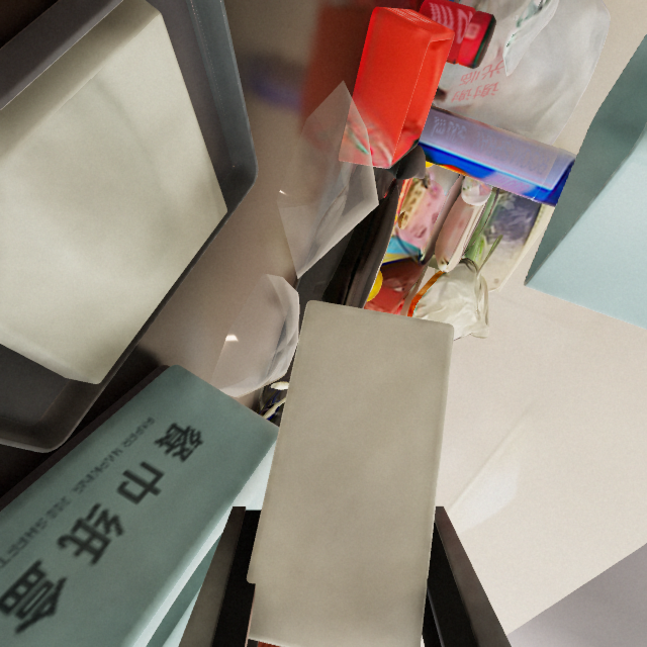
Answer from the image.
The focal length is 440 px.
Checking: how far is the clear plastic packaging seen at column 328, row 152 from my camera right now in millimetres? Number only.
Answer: 291
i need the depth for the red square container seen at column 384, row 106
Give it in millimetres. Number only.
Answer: 328
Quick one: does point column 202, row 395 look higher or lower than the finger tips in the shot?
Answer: higher
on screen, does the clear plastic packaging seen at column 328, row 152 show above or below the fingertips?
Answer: above
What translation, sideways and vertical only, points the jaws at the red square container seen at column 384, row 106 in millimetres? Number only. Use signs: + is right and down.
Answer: 41, -173
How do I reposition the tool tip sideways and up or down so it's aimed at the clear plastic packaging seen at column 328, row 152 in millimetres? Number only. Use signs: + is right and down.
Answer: -2, -137
